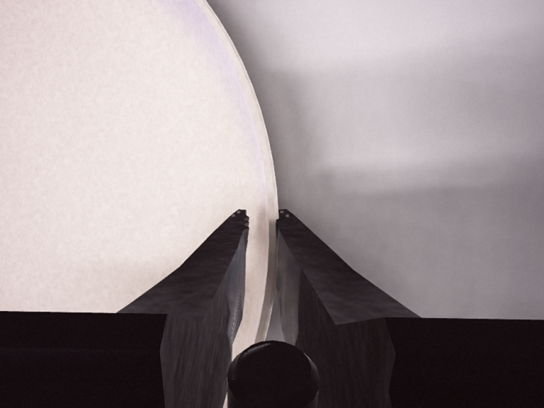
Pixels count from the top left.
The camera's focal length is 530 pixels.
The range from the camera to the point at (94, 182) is 0.169 metres.
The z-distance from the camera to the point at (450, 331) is 0.063 metres.
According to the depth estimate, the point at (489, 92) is 0.145 metres from the camera.
